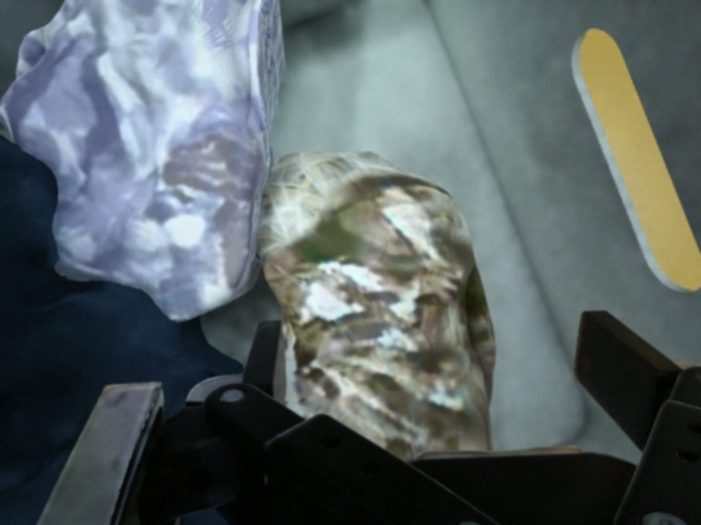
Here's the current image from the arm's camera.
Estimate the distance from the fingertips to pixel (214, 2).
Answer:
12.9 cm
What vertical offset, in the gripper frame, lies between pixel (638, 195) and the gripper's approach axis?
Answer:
up by 1.3 cm
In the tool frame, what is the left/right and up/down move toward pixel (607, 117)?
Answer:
right by 13.2 cm and up by 5.5 cm
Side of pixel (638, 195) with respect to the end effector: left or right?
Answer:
right
